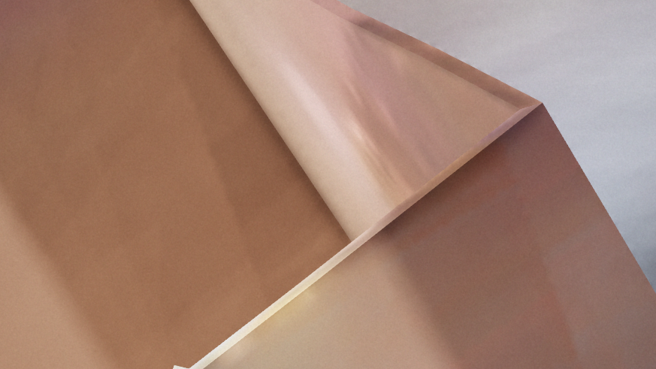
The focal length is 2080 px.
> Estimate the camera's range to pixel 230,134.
118.5 cm
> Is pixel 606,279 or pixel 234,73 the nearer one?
pixel 606,279
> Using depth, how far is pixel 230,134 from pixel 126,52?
8.0 cm
